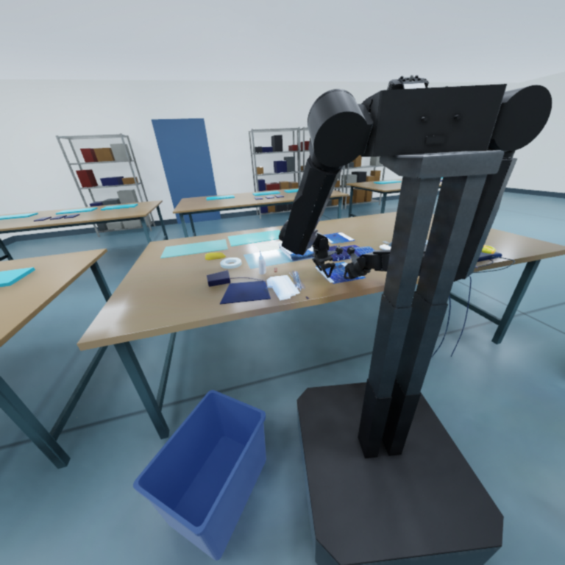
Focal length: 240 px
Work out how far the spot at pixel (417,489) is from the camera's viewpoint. 84 cm
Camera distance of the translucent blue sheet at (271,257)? 146 cm
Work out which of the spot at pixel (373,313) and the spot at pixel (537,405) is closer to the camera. The spot at pixel (537,405)
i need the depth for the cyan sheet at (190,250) 164 cm
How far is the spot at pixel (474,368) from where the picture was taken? 157 cm
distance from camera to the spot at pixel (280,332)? 199 cm
